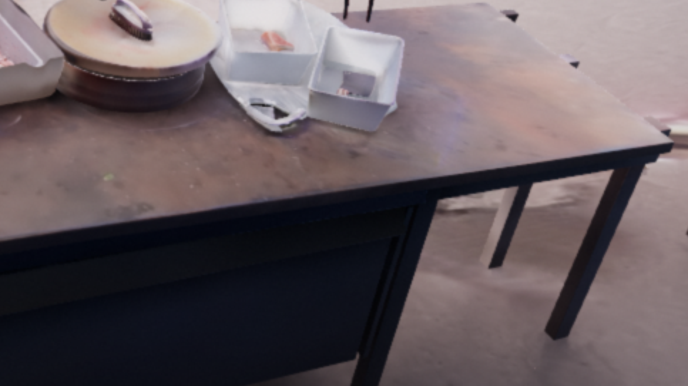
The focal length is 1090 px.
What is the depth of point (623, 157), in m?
2.82
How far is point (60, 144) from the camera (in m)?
2.42
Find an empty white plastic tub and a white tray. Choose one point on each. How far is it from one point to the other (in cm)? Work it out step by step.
Empty white plastic tub: at (328, 104), depth ≈ 262.7 cm
White tray: at (244, 54), depth ≈ 269.5 cm
Difference in the image plane ≈ 24.0 cm
Depth difference = 269.5 - 262.7 = 6.8 cm
Distance = sqrt(difference in the image plane^2 + depth difference^2) = sqrt(24.0^2 + 6.8^2) = 24.9 cm
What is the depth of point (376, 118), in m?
2.63
